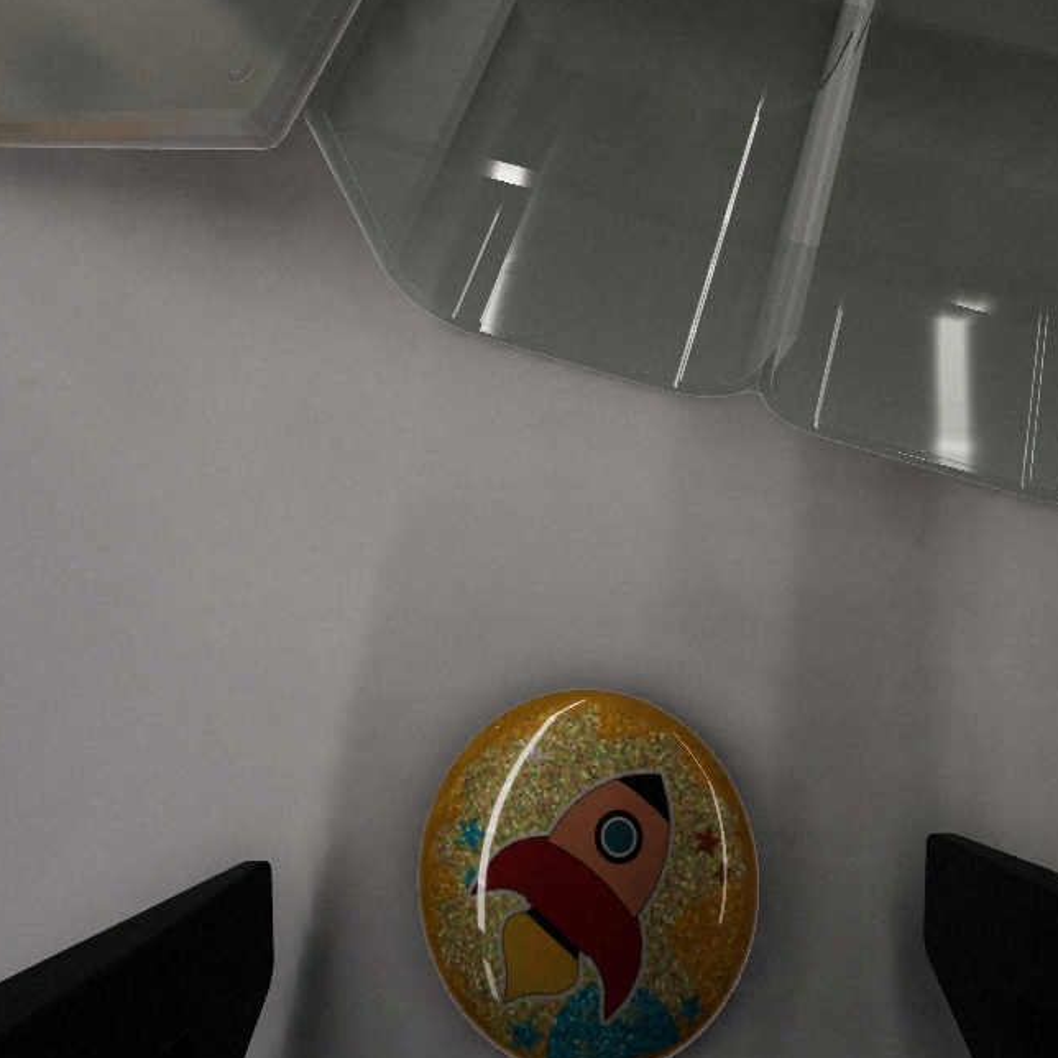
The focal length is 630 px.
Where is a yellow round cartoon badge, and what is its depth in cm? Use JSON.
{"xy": [552, 909], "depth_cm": 7.9}
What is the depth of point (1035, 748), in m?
0.091
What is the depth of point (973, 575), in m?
0.098
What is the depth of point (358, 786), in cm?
8.9
